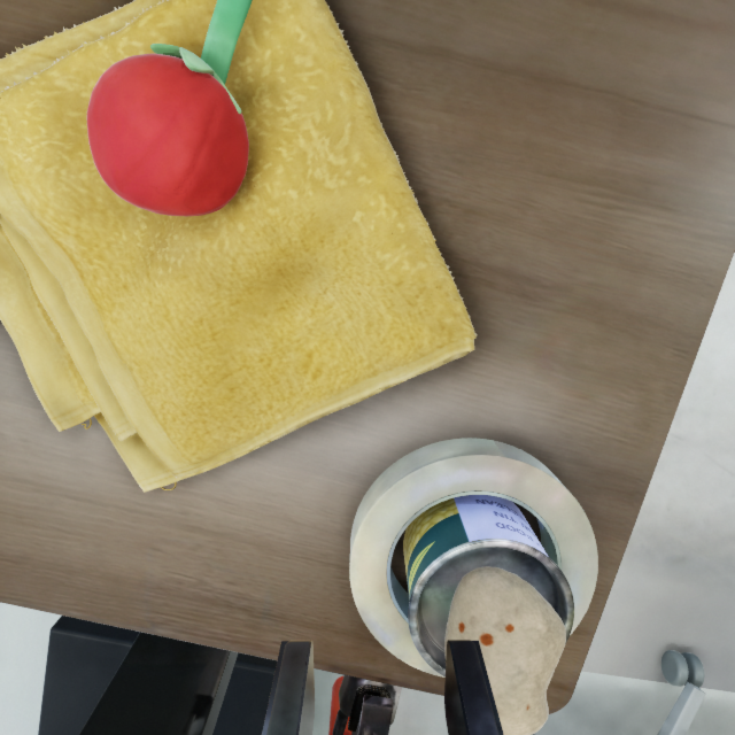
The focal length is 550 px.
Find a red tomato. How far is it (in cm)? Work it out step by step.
Location: (178, 151)
Opposite edges: (88, 105), (239, 109)
Apparent size = √((239 − 88)² + (109 − 105)²) = 151 px
Actual size ≈ 4.8 cm
Distance = focal length × actual size ÷ apparent size = 550 × 4.8 ÷ 151 = 17.5 cm
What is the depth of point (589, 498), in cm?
27.1
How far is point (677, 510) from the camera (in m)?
1.039
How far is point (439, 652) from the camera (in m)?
0.231
